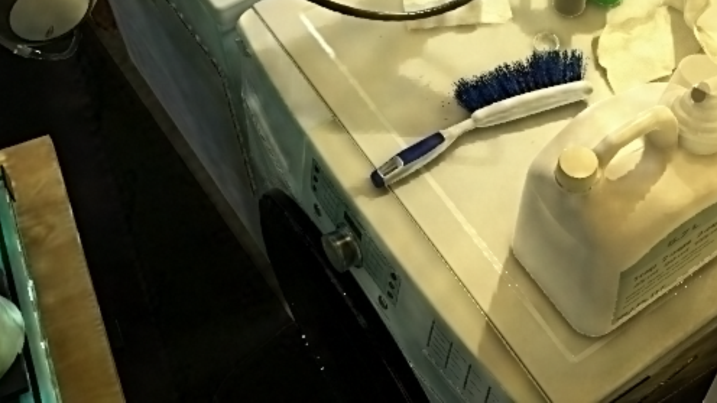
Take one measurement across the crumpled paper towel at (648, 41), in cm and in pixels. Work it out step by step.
Actual size ~ 14.3 cm
Endpoints: (600, 67), (700, 15)
Size in pixels = sqrt((700 - 600)**2 + (67 - 15)**2) = 113 px
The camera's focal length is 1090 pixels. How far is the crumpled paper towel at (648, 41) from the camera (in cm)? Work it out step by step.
Depth = focal length * actual size / size in pixels = 1090 * 14.3 / 113 = 137.9 cm
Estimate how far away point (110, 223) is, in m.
2.37
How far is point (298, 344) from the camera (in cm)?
221.6
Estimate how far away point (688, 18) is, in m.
1.36
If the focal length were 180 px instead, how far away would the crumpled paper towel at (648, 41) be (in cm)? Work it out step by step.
Depth = focal length * actual size / size in pixels = 180 * 14.3 / 113 = 22.8 cm
